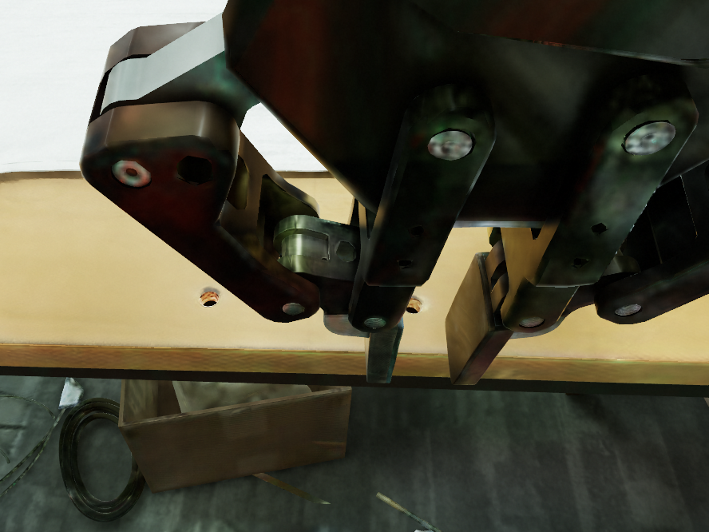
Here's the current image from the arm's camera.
What's the left-right separation from the fingertips to point (434,269)? Say it as you would aloud.
Answer: right two centimetres
Estimate the sideways and vertical offset of point (40,117) from the gripper's line of sight. Say it as you would aloud.
Answer: left seventeen centimetres / up sixteen centimetres
how far do I still have to push forward to be even with point (434,269)
Say it as you would aloud.
Answer: five centimetres
By how much should the gripper move forward to bring its tips level with point (40,117)? Say it as you would aloud.
Answer: six centimetres
image from the wrist: is it up or down to get on point (434,269)
Answer: up
